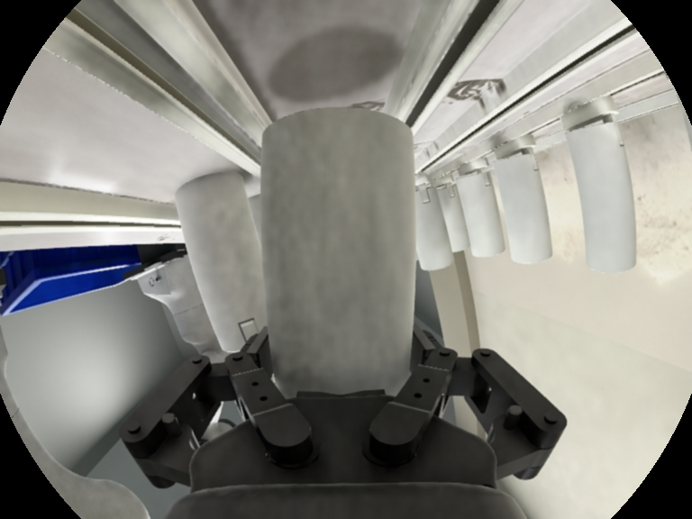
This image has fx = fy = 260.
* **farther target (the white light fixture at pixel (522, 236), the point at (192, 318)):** the point at (192, 318)
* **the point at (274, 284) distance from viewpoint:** 10.1 cm
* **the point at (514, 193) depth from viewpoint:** 31.1 cm
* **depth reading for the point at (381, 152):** 8.9 cm
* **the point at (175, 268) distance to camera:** 55.6 cm
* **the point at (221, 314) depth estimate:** 20.7 cm
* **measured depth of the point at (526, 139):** 27.5 cm
